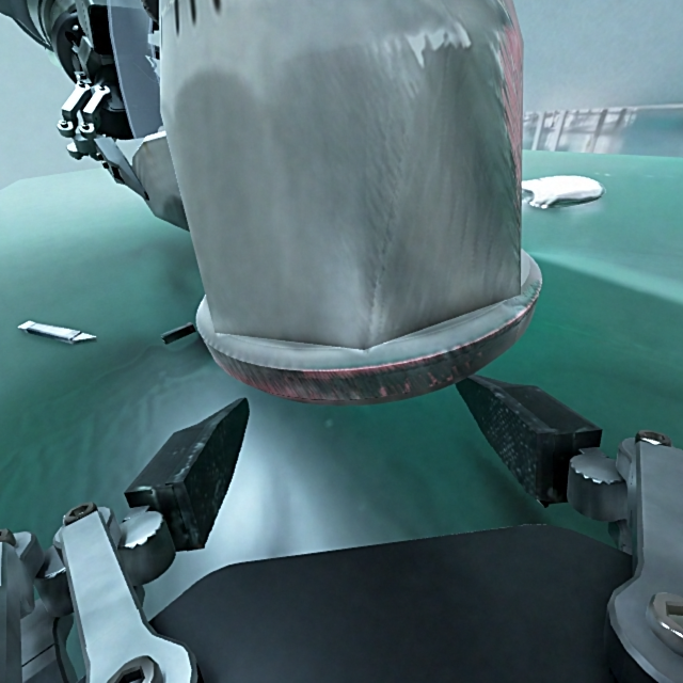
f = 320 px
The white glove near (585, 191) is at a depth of 42.1 cm.
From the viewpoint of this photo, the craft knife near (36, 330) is 26.8 cm away.
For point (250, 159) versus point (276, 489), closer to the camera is point (250, 159).
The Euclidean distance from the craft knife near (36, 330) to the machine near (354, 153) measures 32.1 cm.
